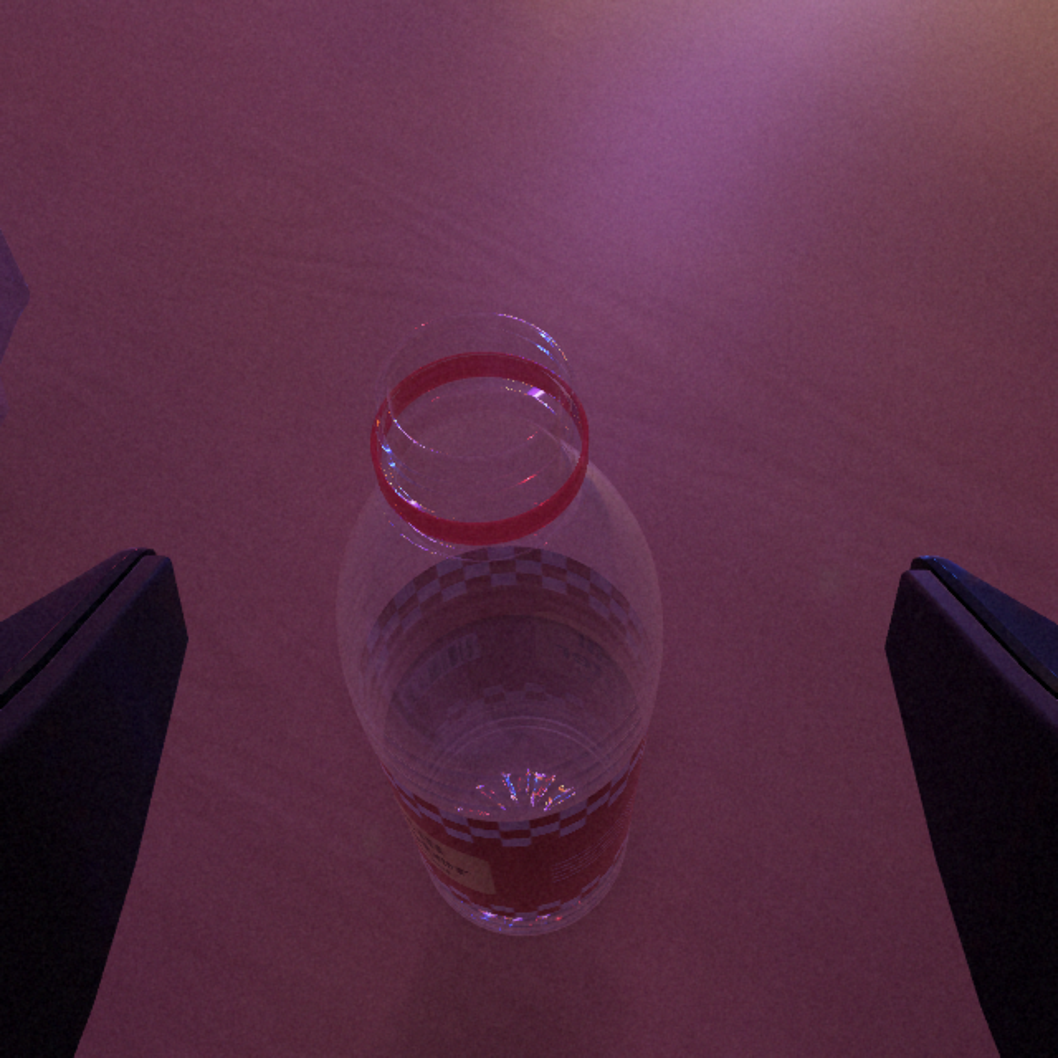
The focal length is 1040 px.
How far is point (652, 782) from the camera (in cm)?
33.8
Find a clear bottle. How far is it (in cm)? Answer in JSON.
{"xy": [528, 607], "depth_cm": 15.7}
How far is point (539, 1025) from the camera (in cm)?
30.1
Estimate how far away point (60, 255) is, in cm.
47.5
